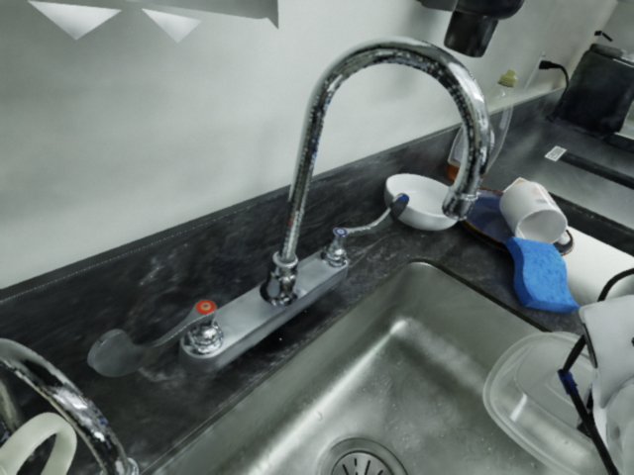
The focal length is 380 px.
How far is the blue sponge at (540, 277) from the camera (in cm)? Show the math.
Physical size: about 11.4 cm
Edge pixels: (528, 239), (550, 310)
Size in the image = sqrt((550 - 528)^2 + (310 - 239)^2) = 74 px
Distance from the camera = focal length * physical size / size in the image = 380 * 11.4 / 74 = 58.5 cm
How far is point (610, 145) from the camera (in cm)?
141.4
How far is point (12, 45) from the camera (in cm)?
20.2
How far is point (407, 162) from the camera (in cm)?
70.2
